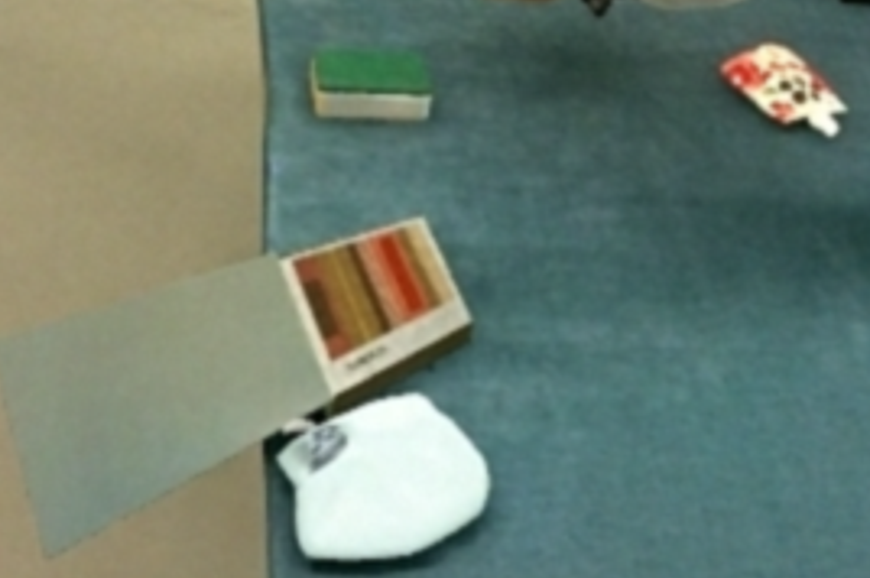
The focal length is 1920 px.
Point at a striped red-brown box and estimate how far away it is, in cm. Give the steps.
Location: (378, 313)
Endpoints: (16, 450), (466, 309)
Apparent size = sqrt((466 - 16)**2 + (450 - 309)**2) = 472 px
Real size ~ 35.9 cm
Distance from the camera = focal length * real size / apparent size = 1920 * 35.9 / 472 = 146.0 cm
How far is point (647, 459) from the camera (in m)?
1.46
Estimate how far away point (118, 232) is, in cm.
271.7
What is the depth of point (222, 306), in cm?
147.4
